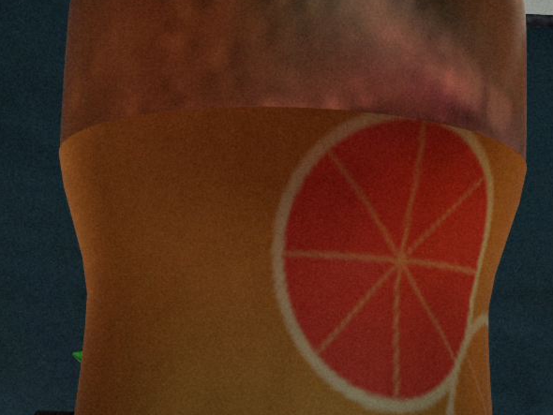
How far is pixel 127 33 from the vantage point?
0.403ft

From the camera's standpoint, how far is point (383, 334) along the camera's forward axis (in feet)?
0.383

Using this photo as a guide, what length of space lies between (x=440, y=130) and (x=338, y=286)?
22 mm

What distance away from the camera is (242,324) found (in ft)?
0.378

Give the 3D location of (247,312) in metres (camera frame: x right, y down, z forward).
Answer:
(-0.003, 0.012, 0.115)

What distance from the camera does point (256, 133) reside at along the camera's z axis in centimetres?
11.4

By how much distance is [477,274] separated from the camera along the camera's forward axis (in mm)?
128

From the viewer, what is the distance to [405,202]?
0.117m

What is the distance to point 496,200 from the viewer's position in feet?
0.418

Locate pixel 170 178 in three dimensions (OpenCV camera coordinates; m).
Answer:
(-0.013, -0.003, 0.118)

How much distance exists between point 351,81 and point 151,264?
0.033 meters

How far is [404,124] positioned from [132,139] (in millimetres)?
33

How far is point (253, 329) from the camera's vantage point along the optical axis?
0.377ft

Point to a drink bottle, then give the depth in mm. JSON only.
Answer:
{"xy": [276, 258], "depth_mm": 115}
